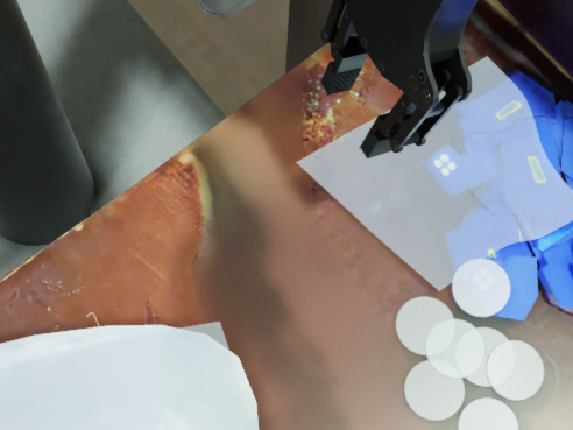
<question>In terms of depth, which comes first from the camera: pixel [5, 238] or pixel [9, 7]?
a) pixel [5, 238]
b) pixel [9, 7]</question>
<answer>b)</answer>
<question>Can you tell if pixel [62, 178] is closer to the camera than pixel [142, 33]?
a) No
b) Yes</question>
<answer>b)</answer>
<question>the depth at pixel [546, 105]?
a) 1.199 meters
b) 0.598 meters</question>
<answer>b)</answer>
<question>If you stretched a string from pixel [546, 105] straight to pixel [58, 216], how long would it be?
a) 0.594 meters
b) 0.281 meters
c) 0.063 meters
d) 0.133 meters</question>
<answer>a)</answer>
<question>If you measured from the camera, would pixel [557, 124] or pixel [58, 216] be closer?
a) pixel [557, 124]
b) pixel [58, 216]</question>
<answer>a)</answer>
